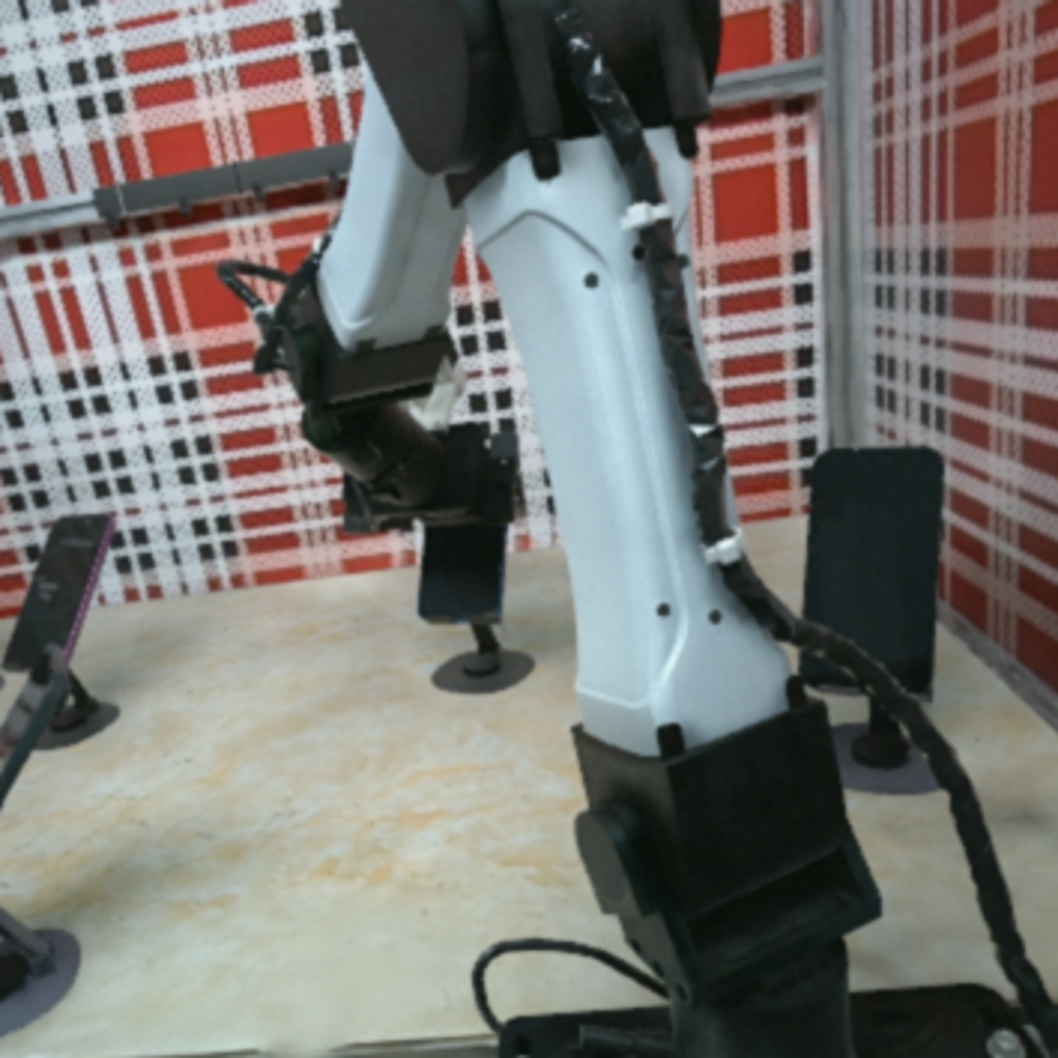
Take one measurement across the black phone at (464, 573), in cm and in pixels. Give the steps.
Real size ≈ 7.1 cm
Opposite edges: (421, 570), (504, 576)
Size in pixels = √((504 − 421)² + (576 − 570)²) = 83 px
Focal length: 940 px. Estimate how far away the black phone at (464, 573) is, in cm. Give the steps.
Depth = focal length × real size / size in pixels = 940 × 7.1 / 83 = 80.4 cm
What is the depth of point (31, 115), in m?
1.003
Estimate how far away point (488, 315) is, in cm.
106.0
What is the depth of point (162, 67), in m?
0.979
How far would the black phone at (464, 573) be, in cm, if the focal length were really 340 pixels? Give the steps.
Depth = focal length × real size / size in pixels = 340 × 7.1 / 83 = 29.1 cm
